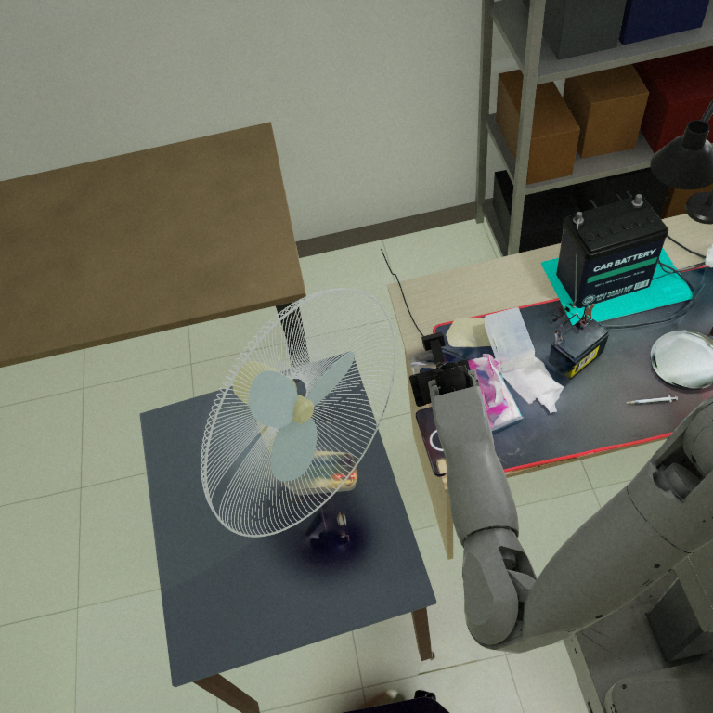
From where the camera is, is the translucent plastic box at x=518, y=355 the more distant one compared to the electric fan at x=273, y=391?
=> Yes
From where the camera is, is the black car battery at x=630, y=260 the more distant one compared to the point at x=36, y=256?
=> No
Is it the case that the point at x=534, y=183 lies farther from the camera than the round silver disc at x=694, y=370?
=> Yes
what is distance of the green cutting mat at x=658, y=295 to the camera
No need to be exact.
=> 6 ft
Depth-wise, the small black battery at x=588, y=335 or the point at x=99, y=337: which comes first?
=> The small black battery at x=588, y=335
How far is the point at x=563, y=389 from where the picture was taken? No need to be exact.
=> 5 ft
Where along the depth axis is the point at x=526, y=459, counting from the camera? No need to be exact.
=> 5 ft
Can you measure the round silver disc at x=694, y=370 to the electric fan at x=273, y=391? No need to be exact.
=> 3 ft
